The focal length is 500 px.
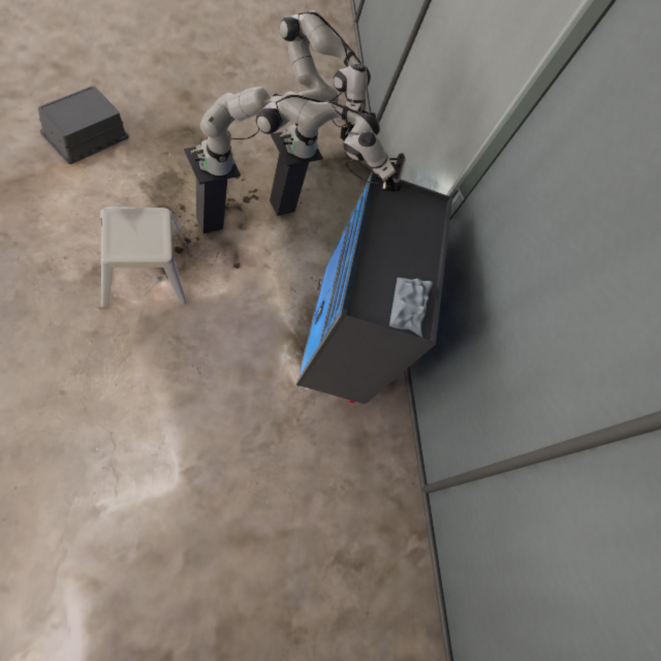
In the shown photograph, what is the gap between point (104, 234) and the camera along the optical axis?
247.8 cm

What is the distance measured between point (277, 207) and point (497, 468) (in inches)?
81.58

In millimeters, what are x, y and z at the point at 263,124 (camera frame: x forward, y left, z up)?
(2101, 281, 868)

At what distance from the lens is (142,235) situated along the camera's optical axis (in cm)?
253.0

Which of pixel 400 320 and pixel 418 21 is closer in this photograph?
pixel 400 320

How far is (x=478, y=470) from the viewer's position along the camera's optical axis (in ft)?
7.229

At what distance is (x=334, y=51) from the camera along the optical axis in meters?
2.316

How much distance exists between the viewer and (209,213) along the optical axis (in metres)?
2.923

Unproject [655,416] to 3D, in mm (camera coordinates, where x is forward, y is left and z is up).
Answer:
(1359, -885, -235)

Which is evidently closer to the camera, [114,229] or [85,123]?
[114,229]

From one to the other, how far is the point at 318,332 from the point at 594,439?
1.297 metres

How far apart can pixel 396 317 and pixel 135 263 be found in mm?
1344

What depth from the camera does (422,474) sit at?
276.9 cm

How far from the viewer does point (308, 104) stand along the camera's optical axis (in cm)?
204.0

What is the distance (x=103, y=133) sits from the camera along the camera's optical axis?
3.091m

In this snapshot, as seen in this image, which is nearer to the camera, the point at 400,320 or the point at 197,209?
the point at 400,320

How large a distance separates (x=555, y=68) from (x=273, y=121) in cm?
109.3
